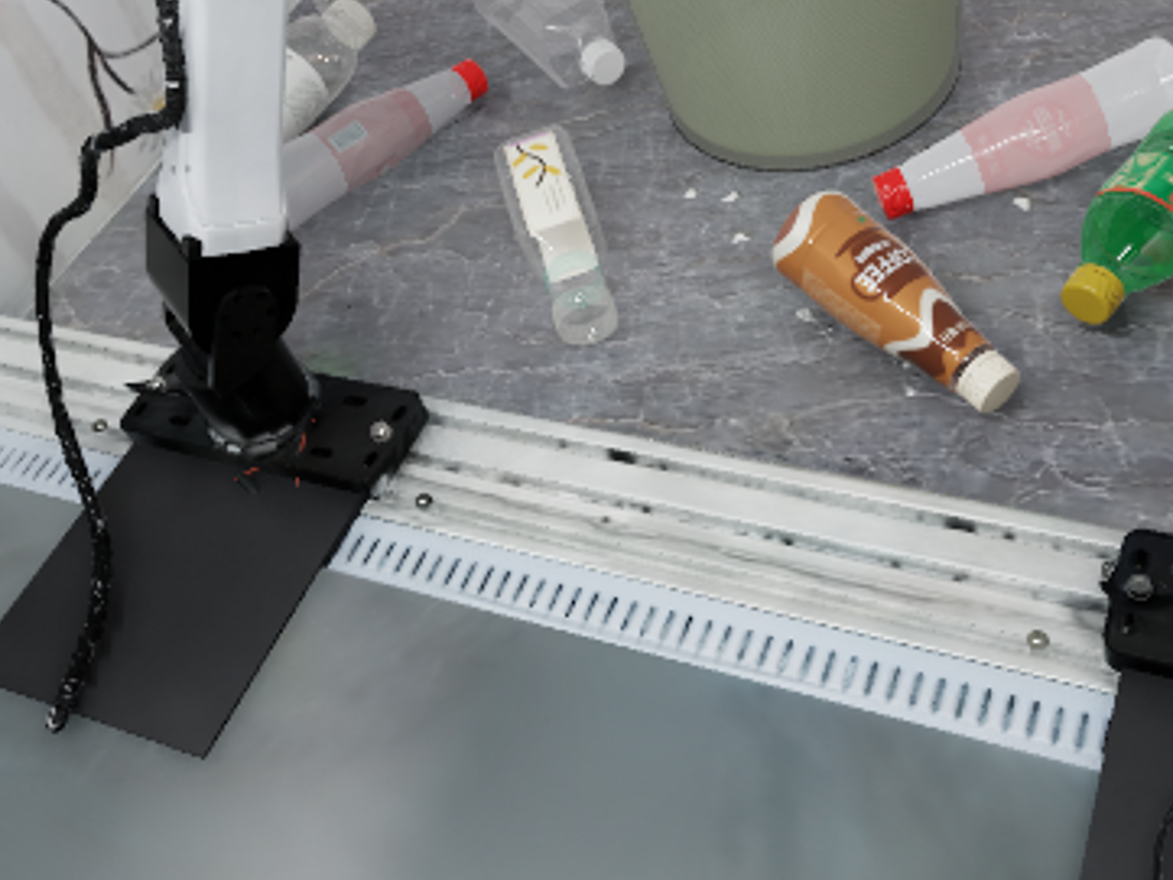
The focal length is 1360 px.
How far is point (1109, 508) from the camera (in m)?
0.699
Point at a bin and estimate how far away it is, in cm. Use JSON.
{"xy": [748, 21], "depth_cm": 82.5}
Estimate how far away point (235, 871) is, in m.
0.663
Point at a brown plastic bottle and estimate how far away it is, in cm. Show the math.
Position in the image: (875, 293)
Opposite edges: (790, 215), (968, 364)
Size in pixels = sqrt((968 - 790)^2 + (364 - 215)^2) = 232 px
Physical size: about 13.8 cm
Depth = focal length * physical size / size in pixels = 1360 * 13.8 / 232 = 80.9 cm
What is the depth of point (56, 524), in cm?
84.9
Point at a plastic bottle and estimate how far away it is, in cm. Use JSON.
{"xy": [329, 147], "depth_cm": 97.8}
